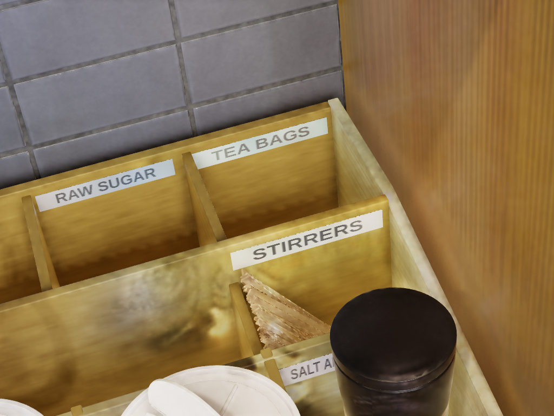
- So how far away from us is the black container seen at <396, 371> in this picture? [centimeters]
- 50.8 cm
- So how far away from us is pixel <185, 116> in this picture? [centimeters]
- 69.3 cm
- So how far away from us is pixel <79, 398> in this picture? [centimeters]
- 64.5 cm
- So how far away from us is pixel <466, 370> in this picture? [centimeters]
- 56.9 cm
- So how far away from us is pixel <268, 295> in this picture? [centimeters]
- 62.2 cm
